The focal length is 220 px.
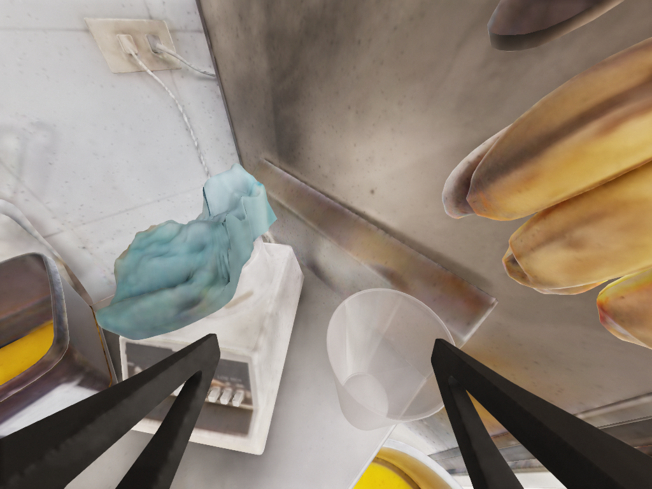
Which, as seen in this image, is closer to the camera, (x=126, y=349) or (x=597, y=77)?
(x=597, y=77)

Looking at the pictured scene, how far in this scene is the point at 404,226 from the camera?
259 mm

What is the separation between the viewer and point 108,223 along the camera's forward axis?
0.502m

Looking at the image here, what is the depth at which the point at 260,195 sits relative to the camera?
0.742ft

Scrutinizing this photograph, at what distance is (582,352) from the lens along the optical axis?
0.183 m

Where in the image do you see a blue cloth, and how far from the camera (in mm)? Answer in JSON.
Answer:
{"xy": [158, 262], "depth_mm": 170}

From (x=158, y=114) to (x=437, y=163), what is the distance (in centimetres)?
55.8

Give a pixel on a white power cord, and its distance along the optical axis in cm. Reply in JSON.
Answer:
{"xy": [123, 38], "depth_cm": 36.5}

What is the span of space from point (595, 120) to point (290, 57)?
302 mm

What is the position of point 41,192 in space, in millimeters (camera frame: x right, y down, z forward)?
(-526, -96, 412)

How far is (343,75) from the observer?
0.226 metres

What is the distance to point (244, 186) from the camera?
232 mm

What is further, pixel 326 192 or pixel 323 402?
pixel 326 192

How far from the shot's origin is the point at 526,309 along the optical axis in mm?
200

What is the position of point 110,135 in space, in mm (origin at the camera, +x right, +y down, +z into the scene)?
(-420, -212, 434)

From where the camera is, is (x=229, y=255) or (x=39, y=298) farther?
(x=39, y=298)

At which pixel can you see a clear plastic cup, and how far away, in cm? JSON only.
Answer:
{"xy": [381, 343], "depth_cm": 24.3}

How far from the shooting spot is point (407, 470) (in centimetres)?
50.8

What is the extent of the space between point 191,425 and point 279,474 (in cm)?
21.7

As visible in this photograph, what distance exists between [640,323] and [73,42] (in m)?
0.687
